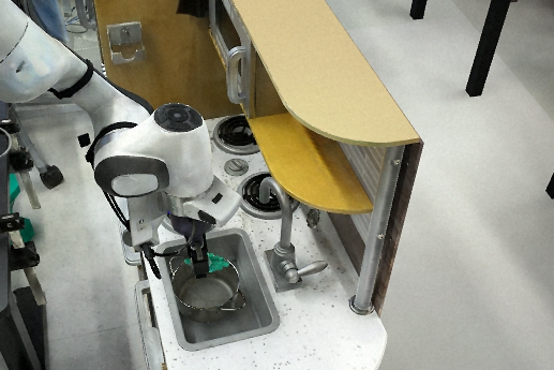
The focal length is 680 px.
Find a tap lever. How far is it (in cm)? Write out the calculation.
Position in the image: (314, 267)
Endpoints: (285, 275), (320, 260)
Apparent span = √((320 − 285)² + (275 − 260)²) = 38 px
Real span ≈ 7.0 cm
Distance from the camera = focal length × real span ÷ apparent span = 680 × 7.0 ÷ 38 = 125.3 cm
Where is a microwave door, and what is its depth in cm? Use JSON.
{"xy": [240, 62], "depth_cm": 124.2}
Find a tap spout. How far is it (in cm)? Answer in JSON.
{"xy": [285, 240], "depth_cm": 121.5}
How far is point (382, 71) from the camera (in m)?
2.715
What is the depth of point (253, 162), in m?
1.505
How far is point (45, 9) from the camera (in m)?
2.013
